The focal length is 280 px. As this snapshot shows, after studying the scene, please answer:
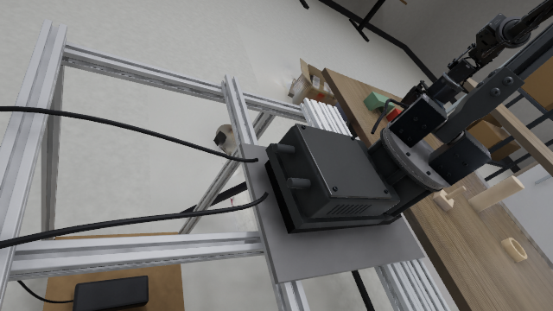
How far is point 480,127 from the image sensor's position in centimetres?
180.4

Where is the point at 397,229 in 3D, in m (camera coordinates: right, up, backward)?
(0.168, -0.102, -0.390)

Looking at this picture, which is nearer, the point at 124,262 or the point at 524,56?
the point at 124,262

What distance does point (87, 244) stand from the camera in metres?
0.21

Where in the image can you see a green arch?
(377, 99)

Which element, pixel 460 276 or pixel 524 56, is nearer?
pixel 524 56

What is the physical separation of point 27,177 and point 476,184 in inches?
32.28

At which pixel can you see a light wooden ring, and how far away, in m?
(512, 244), 0.523 m

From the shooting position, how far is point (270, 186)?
0.31 m

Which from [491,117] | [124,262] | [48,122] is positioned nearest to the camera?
[124,262]

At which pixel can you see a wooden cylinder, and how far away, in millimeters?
(501, 193), 541 millimeters

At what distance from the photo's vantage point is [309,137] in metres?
0.28

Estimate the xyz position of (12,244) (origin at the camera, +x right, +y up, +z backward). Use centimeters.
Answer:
(-14.8, -5.0, -15.8)

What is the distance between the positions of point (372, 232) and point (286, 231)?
0.13 metres

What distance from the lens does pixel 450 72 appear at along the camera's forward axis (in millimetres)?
548

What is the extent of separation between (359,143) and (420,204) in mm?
208

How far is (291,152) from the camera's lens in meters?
0.27

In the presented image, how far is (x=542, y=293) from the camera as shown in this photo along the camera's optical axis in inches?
19.66

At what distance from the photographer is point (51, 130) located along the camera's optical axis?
0.40 metres

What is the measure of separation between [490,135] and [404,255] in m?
1.84
